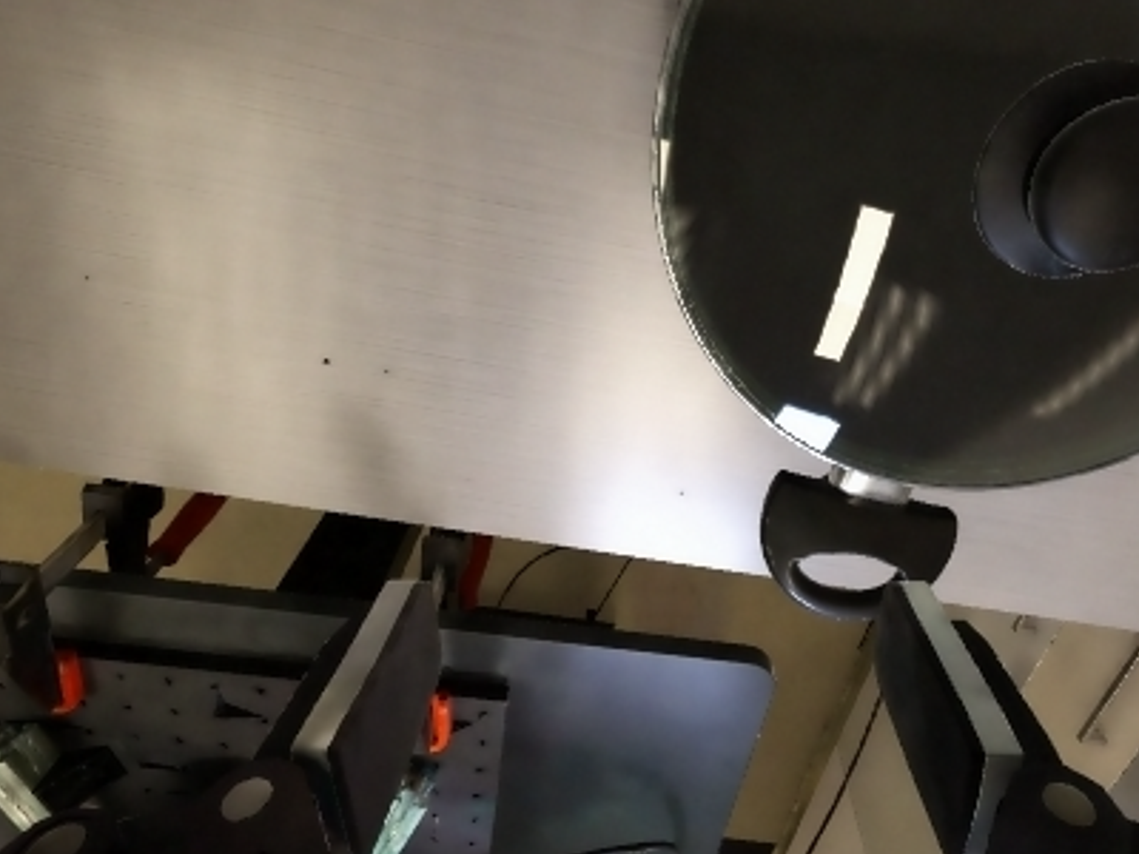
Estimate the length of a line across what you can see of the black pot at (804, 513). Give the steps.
Real span ≈ 8.2 cm
Edges: (760, 519), (942, 573)
Apparent span = √((942 − 760)² + (573 − 519)²) = 190 px
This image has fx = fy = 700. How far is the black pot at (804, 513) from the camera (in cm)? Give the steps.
Distance from the camera = focal length × real span ÷ apparent span = 700 × 8.2 ÷ 190 = 30.2 cm
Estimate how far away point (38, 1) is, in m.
0.295
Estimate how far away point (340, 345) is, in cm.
36.5
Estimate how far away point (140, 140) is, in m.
0.320
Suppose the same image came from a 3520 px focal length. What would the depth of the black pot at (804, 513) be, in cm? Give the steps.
Distance from the camera = focal length × real span ÷ apparent span = 3520 × 8.2 ÷ 190 = 151.9 cm
